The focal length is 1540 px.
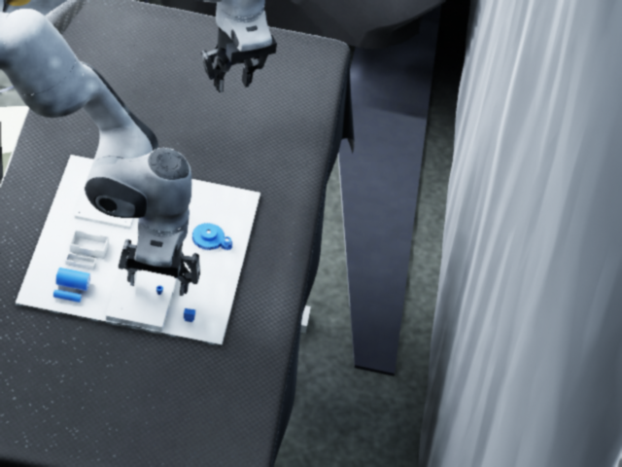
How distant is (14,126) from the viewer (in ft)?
12.410

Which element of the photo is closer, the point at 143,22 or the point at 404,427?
the point at 143,22

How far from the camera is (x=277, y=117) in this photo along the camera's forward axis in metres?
3.202

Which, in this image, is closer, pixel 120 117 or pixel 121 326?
pixel 120 117

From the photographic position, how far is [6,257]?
9.450 feet

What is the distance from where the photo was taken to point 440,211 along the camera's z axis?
4169 millimetres

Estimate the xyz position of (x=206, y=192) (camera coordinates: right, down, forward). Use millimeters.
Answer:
(-206, -81, 3035)

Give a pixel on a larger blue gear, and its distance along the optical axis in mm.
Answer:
(218, 233), 2957 mm

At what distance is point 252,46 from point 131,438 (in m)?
0.741

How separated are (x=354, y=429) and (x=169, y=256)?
1.168 meters

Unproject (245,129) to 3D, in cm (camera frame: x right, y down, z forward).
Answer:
(-13.5, -21.3, 316.8)

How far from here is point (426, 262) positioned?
159.28 inches

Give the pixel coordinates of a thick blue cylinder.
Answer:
[63,280]

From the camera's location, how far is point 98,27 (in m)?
3.318

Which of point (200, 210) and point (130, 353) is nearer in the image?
point (130, 353)

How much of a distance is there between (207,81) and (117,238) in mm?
483

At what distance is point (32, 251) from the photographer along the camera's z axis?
9.503 feet

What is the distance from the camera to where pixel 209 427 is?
2686mm

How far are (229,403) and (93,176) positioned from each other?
0.470 metres
